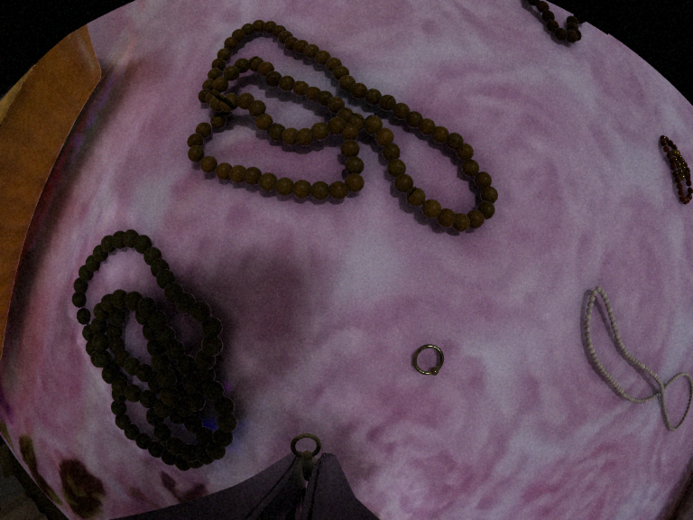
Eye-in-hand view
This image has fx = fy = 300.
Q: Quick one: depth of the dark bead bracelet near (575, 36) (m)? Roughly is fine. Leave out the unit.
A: 0.12
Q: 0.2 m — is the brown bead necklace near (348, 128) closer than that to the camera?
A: yes
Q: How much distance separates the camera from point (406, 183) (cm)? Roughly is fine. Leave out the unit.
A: 11
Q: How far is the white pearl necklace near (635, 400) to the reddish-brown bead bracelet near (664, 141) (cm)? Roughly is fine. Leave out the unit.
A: 17
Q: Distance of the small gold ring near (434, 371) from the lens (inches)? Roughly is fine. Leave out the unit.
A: 4
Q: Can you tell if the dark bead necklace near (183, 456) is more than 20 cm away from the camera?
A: no
